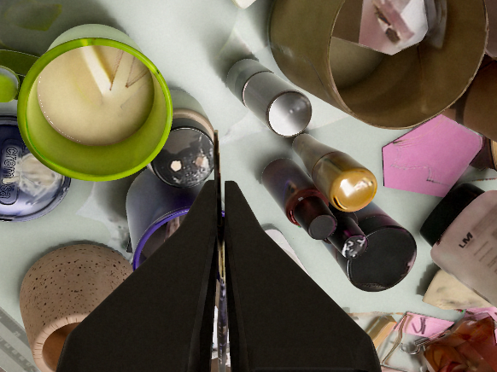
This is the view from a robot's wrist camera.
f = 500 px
### how far do I still have to push forward to be even with the lime green mug seen at (x=82, y=107)
I need it in cm. Roughly is fine.
Roughly 18 centimetres.

### Which direction and how far sideways to align the fingertips with the lime green mug seen at (x=82, y=107)? I need it in cm. Roughly is fine.
Left 9 centimetres.

